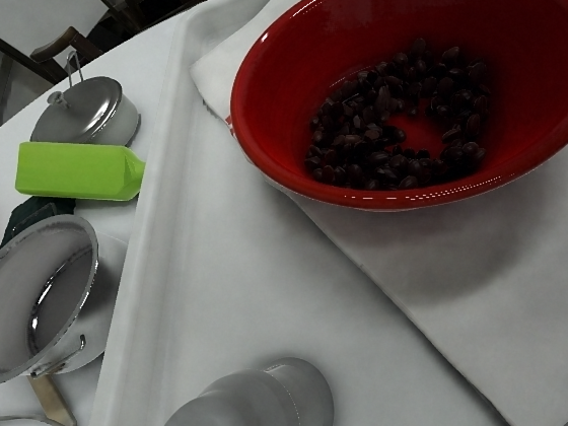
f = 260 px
| d(the steel pot at (28, 285), the wooden utensil at (46, 394)) | 7.9 centimetres |
| viewer distance to the spot at pixel (352, 224) | 14.5 centimetres |
| depth at the wooden utensil at (46, 394) | 17.4 centimetres |
| Distance (the spot at pixel (88, 56), the spot at pixel (116, 18)) | 59.6 centimetres |
| depth offset the spot at pixel (116, 18) relative to the spot at pixel (146, 180) | 110.5 centimetres |
| the steel pot at (28, 285) or the spot at pixel (88, 56) in front | the steel pot at (28, 285) |
| estimated 3D distance, the spot at pixel (417, 121) to the spot at pixel (359, 284) | 11.3 centimetres |
| point-to-point distance the spot at pixel (439, 330)–the spot at pixel (146, 180) | 20.0 centimetres |
